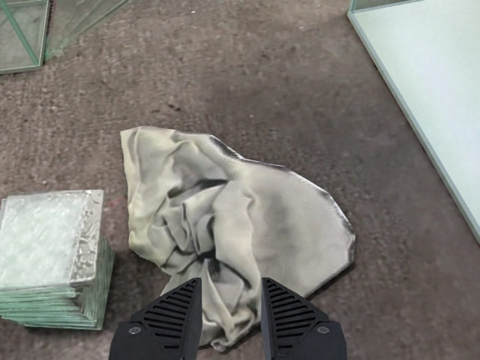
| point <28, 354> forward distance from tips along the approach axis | 10 centimetres. |
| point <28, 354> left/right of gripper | Left. |
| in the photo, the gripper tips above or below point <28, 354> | Above. |
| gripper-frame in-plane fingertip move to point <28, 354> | Left 16 centimetres, then down 10 centimetres. |
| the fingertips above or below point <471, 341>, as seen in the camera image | Above. |
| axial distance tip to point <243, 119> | 26 centimetres. |
